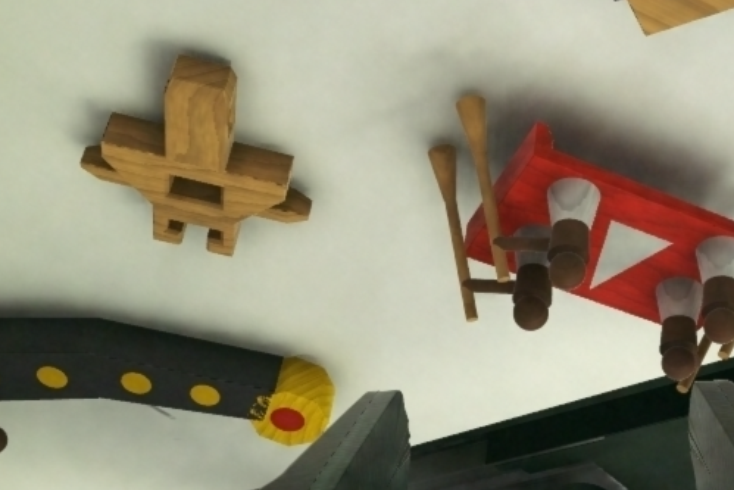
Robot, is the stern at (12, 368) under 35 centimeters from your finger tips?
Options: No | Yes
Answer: Yes
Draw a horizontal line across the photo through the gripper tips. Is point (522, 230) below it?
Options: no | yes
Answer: no
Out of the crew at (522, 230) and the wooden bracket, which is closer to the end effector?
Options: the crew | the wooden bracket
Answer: the crew
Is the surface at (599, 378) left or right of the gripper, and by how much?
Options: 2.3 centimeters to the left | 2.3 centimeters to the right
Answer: 2.3 centimeters to the right
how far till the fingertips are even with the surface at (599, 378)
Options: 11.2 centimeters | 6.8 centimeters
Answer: 11.2 centimeters
